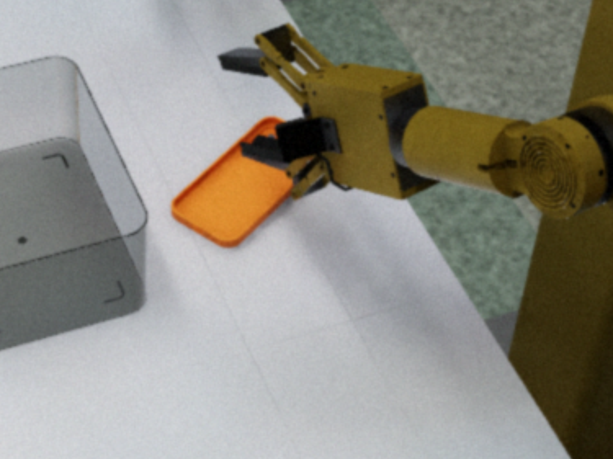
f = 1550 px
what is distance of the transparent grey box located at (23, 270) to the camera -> That's 1.20 m.
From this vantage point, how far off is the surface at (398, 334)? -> Somewhere near 1.29 m.
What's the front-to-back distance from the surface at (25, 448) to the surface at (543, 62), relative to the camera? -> Roughly 1.31 m farther from the camera.
